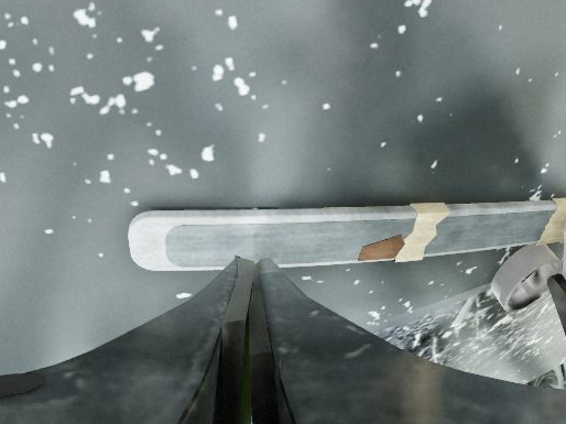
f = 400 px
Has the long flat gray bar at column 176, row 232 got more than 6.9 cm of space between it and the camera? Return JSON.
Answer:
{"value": true}
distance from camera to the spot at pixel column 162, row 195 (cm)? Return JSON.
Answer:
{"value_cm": 9.9}
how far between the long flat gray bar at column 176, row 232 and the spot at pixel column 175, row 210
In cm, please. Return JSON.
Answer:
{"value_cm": 0.6}
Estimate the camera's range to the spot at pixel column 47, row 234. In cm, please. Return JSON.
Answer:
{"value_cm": 9.9}
